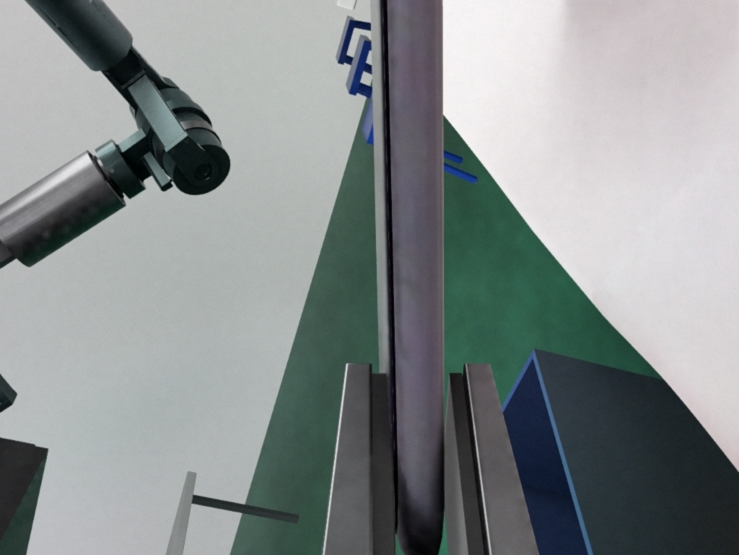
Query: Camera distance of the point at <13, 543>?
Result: roughly 22.4 inches
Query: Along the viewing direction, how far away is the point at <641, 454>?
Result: roughly 47.7 inches
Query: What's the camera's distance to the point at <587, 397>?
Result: roughly 50.7 inches
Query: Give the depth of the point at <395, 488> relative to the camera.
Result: roughly 4.7 inches
